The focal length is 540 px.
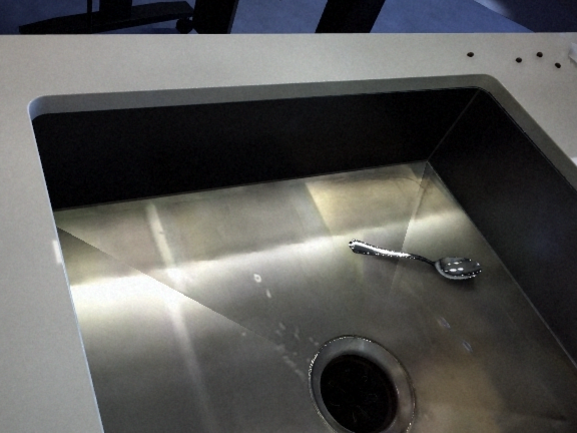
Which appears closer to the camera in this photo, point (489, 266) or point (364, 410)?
point (364, 410)

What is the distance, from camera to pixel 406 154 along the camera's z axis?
0.782m

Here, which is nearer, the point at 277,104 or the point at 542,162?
the point at 277,104

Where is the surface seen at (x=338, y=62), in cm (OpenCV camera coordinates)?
(5.5, -17.3, 60.8)

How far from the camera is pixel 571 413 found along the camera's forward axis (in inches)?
24.36

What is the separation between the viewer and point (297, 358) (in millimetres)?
557

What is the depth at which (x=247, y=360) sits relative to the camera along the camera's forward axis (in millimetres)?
536

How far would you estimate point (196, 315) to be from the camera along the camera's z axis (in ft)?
1.795

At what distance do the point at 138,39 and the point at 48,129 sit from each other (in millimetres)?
129

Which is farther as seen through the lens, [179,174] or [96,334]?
[179,174]

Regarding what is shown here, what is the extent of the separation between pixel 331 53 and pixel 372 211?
216 mm

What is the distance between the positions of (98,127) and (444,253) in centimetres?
45.8

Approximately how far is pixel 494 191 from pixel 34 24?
4.883 ft

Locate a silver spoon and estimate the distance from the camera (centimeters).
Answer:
[457, 268], 69.6 centimeters

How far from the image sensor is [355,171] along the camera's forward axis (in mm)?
754

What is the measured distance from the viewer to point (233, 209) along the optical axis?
64.5cm

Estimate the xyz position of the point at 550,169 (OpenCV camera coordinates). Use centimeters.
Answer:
(30.7, -5.5, 65.2)

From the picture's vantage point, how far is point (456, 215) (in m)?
0.764
